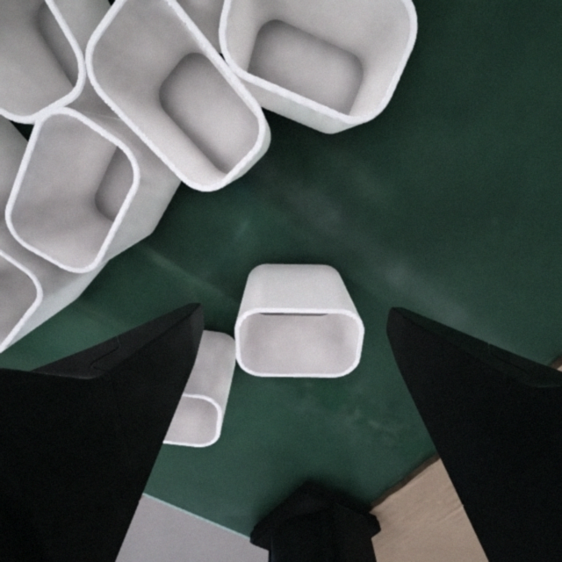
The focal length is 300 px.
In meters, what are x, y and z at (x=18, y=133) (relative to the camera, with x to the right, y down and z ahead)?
(-0.097, -0.054, 0.110)

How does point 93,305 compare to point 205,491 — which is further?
point 205,491

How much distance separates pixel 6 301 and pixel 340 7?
154 mm

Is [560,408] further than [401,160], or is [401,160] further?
[401,160]

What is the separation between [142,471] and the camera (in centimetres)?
7.1

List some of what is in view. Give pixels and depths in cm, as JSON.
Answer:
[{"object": "white plastic housing", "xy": [286, 320], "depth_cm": 13.7}]

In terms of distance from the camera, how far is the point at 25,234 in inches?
3.43

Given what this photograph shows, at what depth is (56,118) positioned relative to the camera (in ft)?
0.25

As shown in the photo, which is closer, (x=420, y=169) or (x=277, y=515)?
(x=420, y=169)

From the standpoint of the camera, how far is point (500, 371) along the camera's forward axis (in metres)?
0.06

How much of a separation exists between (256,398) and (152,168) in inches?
4.99

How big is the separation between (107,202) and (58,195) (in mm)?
24

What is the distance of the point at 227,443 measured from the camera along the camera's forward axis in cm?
17.8

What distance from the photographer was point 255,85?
7.2 cm

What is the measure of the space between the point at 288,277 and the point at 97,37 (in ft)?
0.28

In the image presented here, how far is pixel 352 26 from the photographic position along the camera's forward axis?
0.08 m

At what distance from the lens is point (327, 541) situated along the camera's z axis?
16.6 centimetres

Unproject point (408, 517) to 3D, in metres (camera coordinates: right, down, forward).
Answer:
(0.086, 0.159, 0.200)
